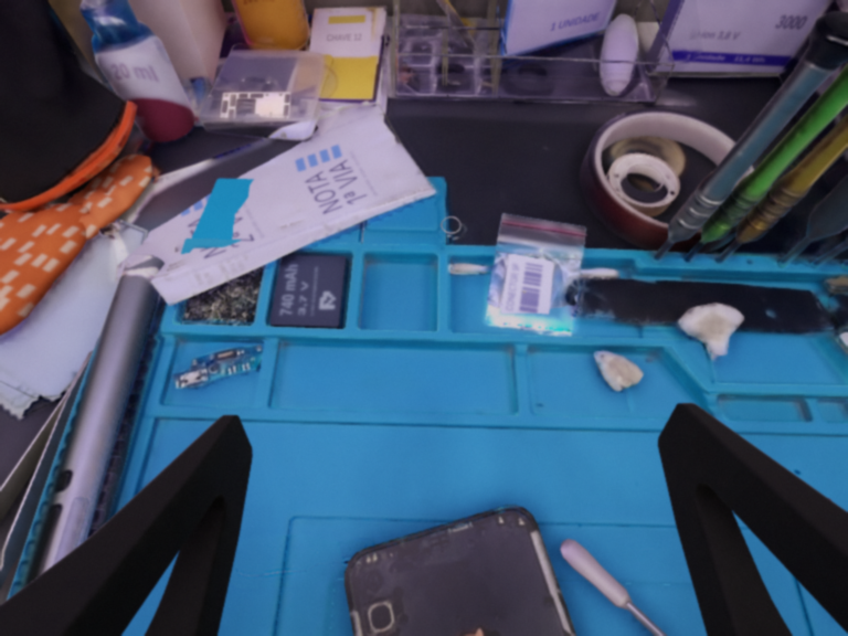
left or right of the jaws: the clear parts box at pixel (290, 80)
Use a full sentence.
From the hand's current position, the clear parts box at pixel (290, 80) is to the left.
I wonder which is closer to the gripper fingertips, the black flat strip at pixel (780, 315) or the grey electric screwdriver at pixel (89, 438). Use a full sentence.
Of the two candidates, the black flat strip and the grey electric screwdriver at pixel (89, 438), the one nearest the TCP is the grey electric screwdriver.
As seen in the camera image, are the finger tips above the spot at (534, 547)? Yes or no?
Yes.
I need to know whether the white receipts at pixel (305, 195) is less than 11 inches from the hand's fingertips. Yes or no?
yes
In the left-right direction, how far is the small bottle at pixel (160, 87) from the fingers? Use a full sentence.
The left-right offset of the small bottle at pixel (160, 87) with respect to the end effector is 5.7 inches to the left.
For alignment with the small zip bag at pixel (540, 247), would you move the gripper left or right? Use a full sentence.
From the hand's current position, the small zip bag is to the right.
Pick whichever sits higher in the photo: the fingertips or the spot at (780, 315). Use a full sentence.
In the photo, the spot at (780, 315) appears higher than the fingertips.
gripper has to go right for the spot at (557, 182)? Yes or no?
yes
